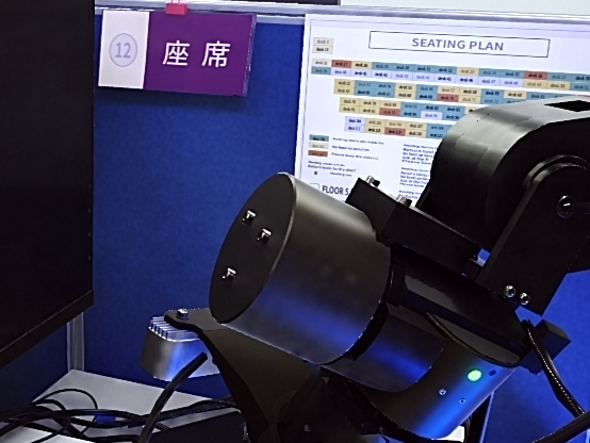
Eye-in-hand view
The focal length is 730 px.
Prompt: Compare the depth of point 588,137 and point 58,31; which is closer to the camera?
a) point 588,137
b) point 58,31
Response: a

Prompt: Do you think point 82,340 or point 413,427 is closer to the camera?
a) point 82,340
b) point 413,427
Response: b

Prompt: Camera distance of point 78,348?
a) 36 inches
b) 20 inches
c) 11 inches
Response: a

Prompt: Say the depth of point 250,60.
a) 52 inches
b) 29 inches
Response: b

Prompt: Report the depth value at point 505,416.
a) 264 inches
b) 31 inches
c) 129 inches
d) 63 inches
Response: b

